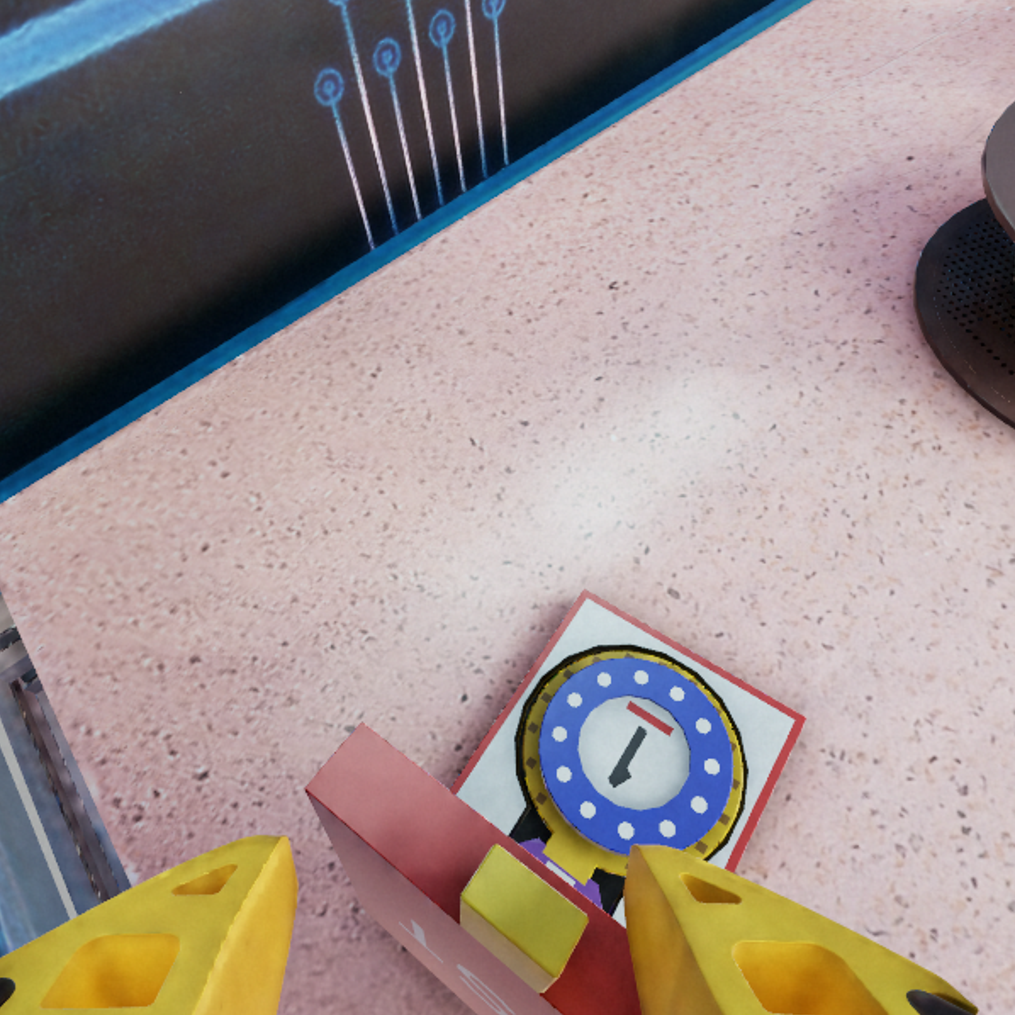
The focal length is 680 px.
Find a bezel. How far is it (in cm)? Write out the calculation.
Location: (555, 759)
Edges: (540, 767), (729, 743)
Size in the image = √((729 - 540)² + (767 - 743)²) = 191 px
Actual size ≈ 6.1 cm
Depth = focal length × actual size / size in the image = 680 × 6.1 / 191 = 21.7 cm
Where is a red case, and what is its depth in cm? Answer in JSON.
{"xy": [476, 932], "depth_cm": 10.4}
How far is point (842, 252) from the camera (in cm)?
35.9
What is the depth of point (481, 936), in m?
0.104
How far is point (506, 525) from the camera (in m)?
0.297
